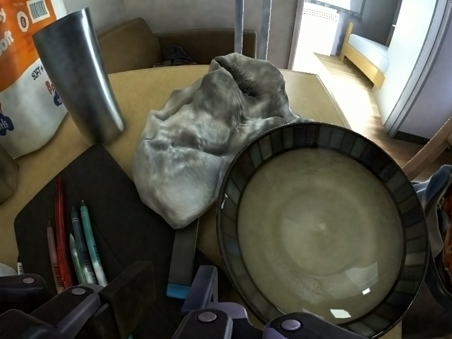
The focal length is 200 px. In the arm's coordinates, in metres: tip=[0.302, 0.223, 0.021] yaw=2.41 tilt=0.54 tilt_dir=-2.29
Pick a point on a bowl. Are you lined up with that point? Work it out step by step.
Bowl: at (326, 245)
Spot straight below the gripper: (197, 289)
Gap right in the image ≈ 0.119 m
Gap up in the image ≈ 0.034 m
Image right, in the arm's axes = (cos(yaw), sin(yaw)) = (cos(2.41), sin(2.41)) = (-0.744, 0.668)
Image up, in the arm's axes = (-sin(yaw), cos(yaw)) = (-0.668, -0.744)
Move = gap right · image right + gap up · image up = 0.119 · (-0.744, 0.668) + 0.034 · (-0.668, -0.744) = (-0.111, 0.054) m
Goal = tip + move = (0.302, 0.223) + (-0.111, 0.054) = (0.191, 0.277) m
Distance to move = √((-0.111)² + 0.054²) = 0.123 m
Lined up (within 0.02 m)? 0.123 ≥ 0.02, so no
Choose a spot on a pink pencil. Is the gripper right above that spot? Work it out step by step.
Pink pencil: at (50, 233)
Spot straight below the gripper: (197, 289)
Gap right in the image ≈ -0.171 m
Gap up in the image ≈ 0.026 m
Image right, in the arm's axes = (cos(yaw), sin(yaw)) = (cos(2.41), sin(2.41)) = (-0.744, 0.668)
Image up, in the arm's axes = (-sin(yaw), cos(yaw)) = (-0.668, -0.744)
Move = gap right · image right + gap up · image up = -0.171 · (-0.744, 0.668) + 0.026 · (-0.668, -0.744) = (0.110, -0.134) m
Goal = tip + move = (0.302, 0.223) + (0.110, -0.134) = (0.412, 0.089) m
Distance to move = √(0.110² + (-0.134)²) = 0.173 m
Lined up (within 0.02 m)? 0.173 ≥ 0.02, so no
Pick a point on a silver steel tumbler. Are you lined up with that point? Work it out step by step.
Silver steel tumbler: at (93, 90)
Spot straight below the gripper: (197, 289)
Gap right in the image ≈ -0.141 m
Gap up in the image ≈ 0.187 m
Image right, in the arm's axes = (cos(yaw), sin(yaw)) = (cos(2.41), sin(2.41)) = (-0.744, 0.668)
Image up, in the arm's axes = (-sin(yaw), cos(yaw)) = (-0.668, -0.744)
Move = gap right · image right + gap up · image up = -0.141 · (-0.744, 0.668) + 0.187 · (-0.668, -0.744) = (-0.020, -0.233) m
Goal = tip + move = (0.302, 0.223) + (-0.020, -0.233) = (0.282, -0.010) m
Distance to move = √((-0.020)² + (-0.233)²) = 0.234 m
Lined up (within 0.02 m)? 0.234 ≥ 0.02, so no
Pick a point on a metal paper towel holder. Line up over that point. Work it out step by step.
Metal paper towel holder: at (265, 30)
Spot straight below the gripper: (197, 289)
Gap right in the image ≈ 0.068 m
Gap up in the image ≈ 0.234 m
Image right, in the arm's axes = (cos(yaw), sin(yaw)) = (cos(2.41), sin(2.41)) = (-0.744, 0.668)
Image up, in the arm's axes = (-sin(yaw), cos(yaw)) = (-0.668, -0.744)
Move = gap right · image right + gap up · image up = 0.068 · (-0.744, 0.668) + 0.234 · (-0.668, -0.744) = (-0.207, -0.129) m
Goal = tip + move = (0.302, 0.223) + (-0.207, -0.129) = (0.095, 0.094) m
Distance to move = √((-0.207)² + (-0.129)²) = 0.244 m
Lined up already (within 0.02 m)? 0.244 ≥ 0.02, so no
